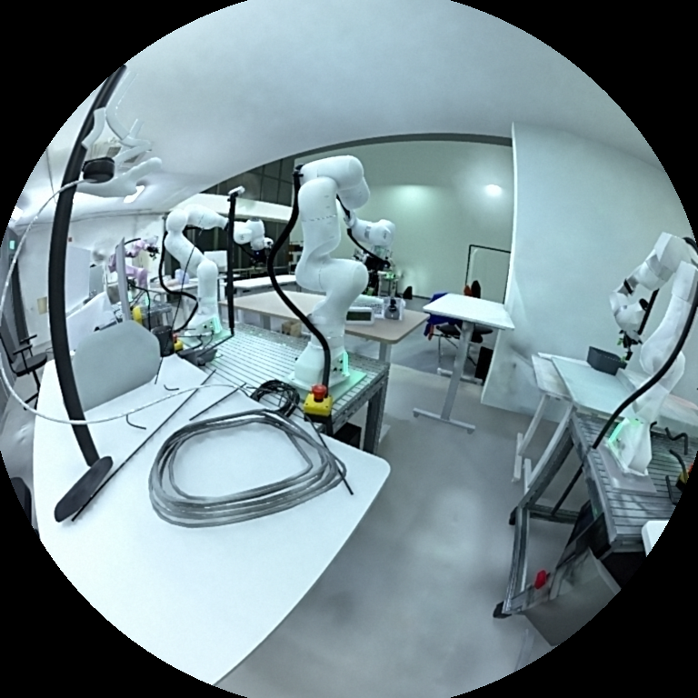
Of the two, the spot at pixel (346, 394) and the spot at pixel (222, 523), the one nearest the camera is the spot at pixel (222, 523).
Looking through the camera, the spot at pixel (547, 516) is about seventy-nine centimetres away.
The distance from the camera to the spot at pixel (548, 363) is one hundred thirty centimetres.
Looking at the spot at pixel (321, 224) and the spot at pixel (248, 224), the one further back is the spot at pixel (248, 224).
In camera coordinates, the spot at pixel (266, 584) has a depth of twenty centimetres.
In the real scene, the spot at pixel (248, 224) and the spot at pixel (321, 224) are separated by eighty-two centimetres, point to point.
